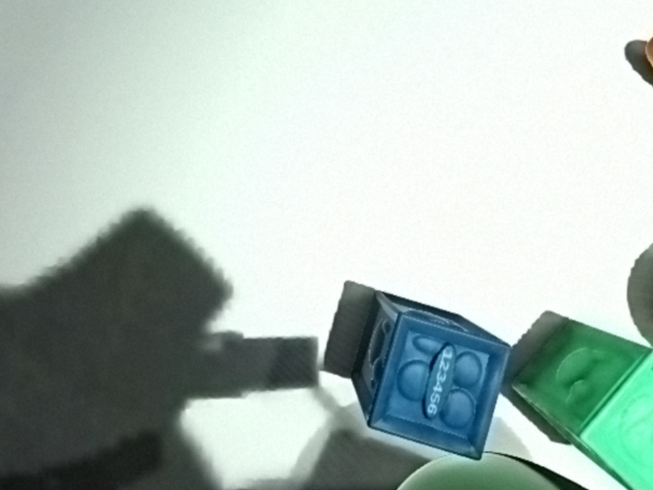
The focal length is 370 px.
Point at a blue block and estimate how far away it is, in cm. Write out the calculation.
Pixel: (420, 367)
Opposite edges: (356, 354), (497, 396)
Size in the image = sqrt((497 - 356)**2 + (396 - 354)**2) = 147 px
Real size ~ 7.4 cm
Depth = focal length * real size / size in the image = 370 * 7.4 / 147 = 18.6 cm
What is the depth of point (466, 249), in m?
0.225
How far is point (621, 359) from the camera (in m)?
0.184
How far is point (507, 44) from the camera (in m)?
0.232
